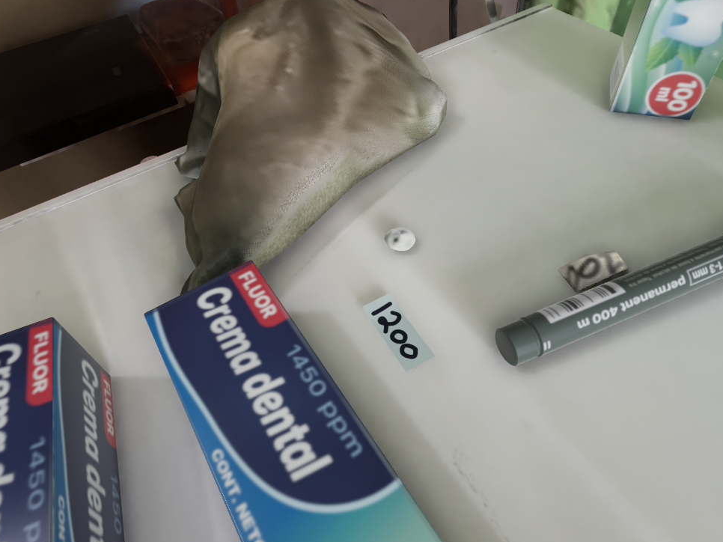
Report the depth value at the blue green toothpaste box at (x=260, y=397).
From where the picture was taken, the blue green toothpaste box at (x=260, y=397) is about 13.8cm away.
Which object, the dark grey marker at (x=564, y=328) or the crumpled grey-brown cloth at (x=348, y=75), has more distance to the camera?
Out of the dark grey marker at (x=564, y=328) and the crumpled grey-brown cloth at (x=348, y=75), the one further from the camera is the crumpled grey-brown cloth.
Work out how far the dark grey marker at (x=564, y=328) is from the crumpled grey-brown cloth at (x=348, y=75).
Between the dark grey marker at (x=564, y=328) and the crumpled grey-brown cloth at (x=348, y=75), the distance is 14.0cm.
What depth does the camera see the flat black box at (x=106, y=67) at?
The range from the camera to the flat black box at (x=106, y=67) is 92.7cm.
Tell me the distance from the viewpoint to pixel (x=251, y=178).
In this image, the depth of pixel (x=251, y=178) is roughly 19.3cm.
